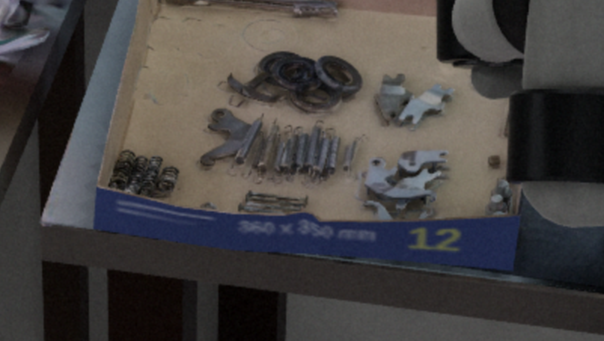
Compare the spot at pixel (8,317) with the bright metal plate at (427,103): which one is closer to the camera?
bright metal plate at (427,103)
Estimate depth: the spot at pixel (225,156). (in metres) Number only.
2.65
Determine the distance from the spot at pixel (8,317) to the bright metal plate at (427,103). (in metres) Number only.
1.21
